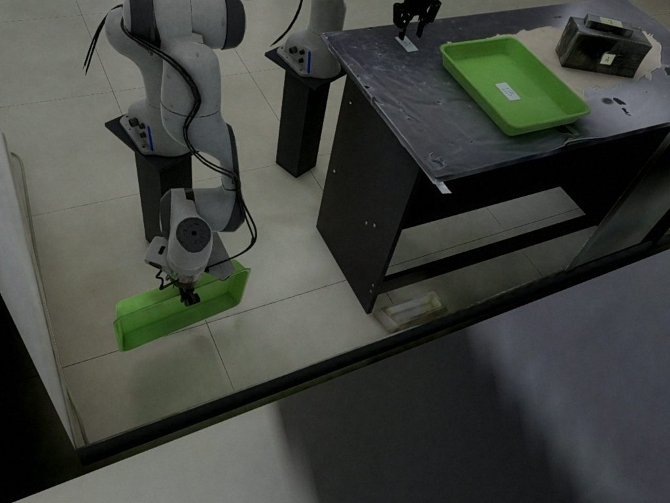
Operator: Give the 3D distance separating the large black block at (610, 54) and the rectangular open container at (391, 317). In metres, please. Answer in JSON.
Robot: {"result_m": 1.01}
Operator: Of the two, the surface at (264, 31) and the rectangular open container at (391, 317), which is closest to the camera? Answer in JSON.
Robot: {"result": "rectangular open container at (391, 317)"}
Operator: From where the camera stands, is the surface at (115, 168) or the large black block at (610, 54) closer? Answer in JSON.
Robot: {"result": "large black block at (610, 54)"}
Operator: How much farther away does the surface at (241, 84) sit than the surface at (449, 277), in metres? Answer in JSON.
Robot: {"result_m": 0.52}
Operator: what depth is the surface at (72, 312) at
In metres, please. Answer in JSON.
Robot: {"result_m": 1.77}
Operator: In this picture, how far from the camera is the surface at (492, 279), in metres? Answer in JSON.
Robot: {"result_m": 2.12}
Operator: Judge whether the surface at (50, 241) lies more than 4 meters away from the camera. Answer in JSON.
Robot: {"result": false}
Operator: Q: distance between the surface at (241, 84) and the surface at (115, 168), in metres? Answer in JSON.
Robot: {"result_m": 0.74}
